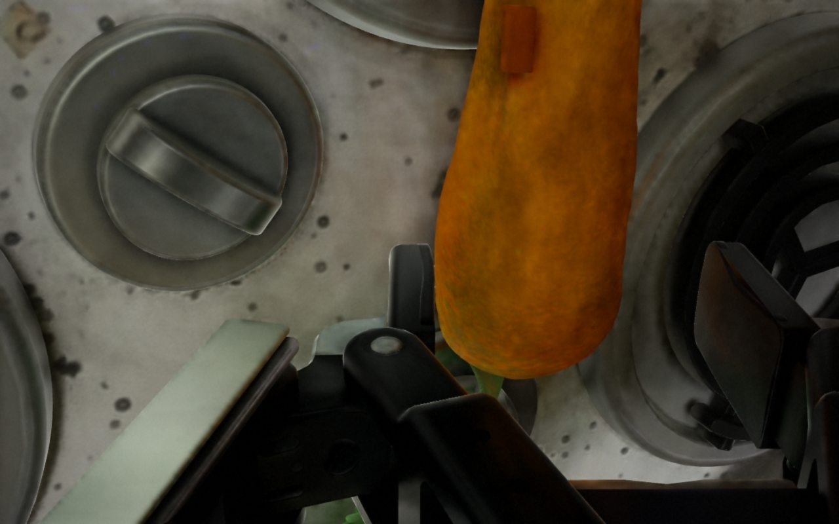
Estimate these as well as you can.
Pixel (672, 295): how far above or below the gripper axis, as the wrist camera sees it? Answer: Shift 24 millimetres down to line up.
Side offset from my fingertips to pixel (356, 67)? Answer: From here, 40 millimetres to the left.
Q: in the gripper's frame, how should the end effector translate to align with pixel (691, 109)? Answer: Correction is 37 millimetres to the right and 23 millimetres up.
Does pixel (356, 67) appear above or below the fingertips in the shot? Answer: Pixel (356, 67) appears above the fingertips in the shot.
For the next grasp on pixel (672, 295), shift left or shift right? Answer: Right, that's it.
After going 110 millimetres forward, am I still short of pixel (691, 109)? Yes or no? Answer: No
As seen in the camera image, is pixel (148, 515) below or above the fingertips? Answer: Pixel (148, 515) appears below the fingertips in the camera image.
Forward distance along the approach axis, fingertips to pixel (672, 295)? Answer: Still 41 millimetres.
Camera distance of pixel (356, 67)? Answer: 173 millimetres.
